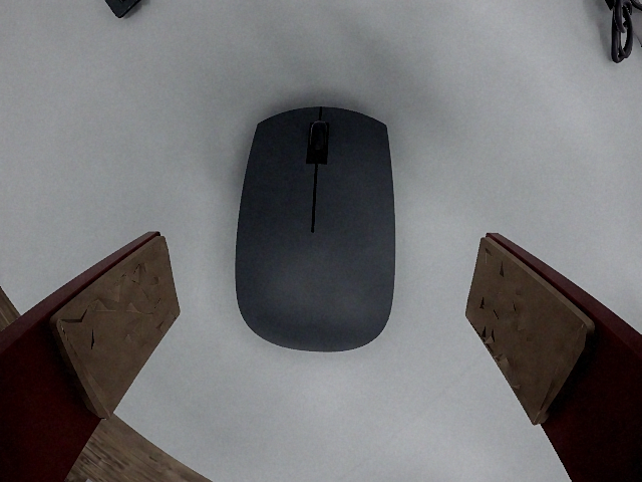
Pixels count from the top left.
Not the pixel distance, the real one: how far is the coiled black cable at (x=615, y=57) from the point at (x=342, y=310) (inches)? 10.7 in
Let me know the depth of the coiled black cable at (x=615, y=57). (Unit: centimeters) 12.5 cm
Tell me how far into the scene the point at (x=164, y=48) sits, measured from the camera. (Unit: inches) 4.8 in
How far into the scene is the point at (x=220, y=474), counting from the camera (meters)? 0.155 m
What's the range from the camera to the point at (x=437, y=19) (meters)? 0.127 m
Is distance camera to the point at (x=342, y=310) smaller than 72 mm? no
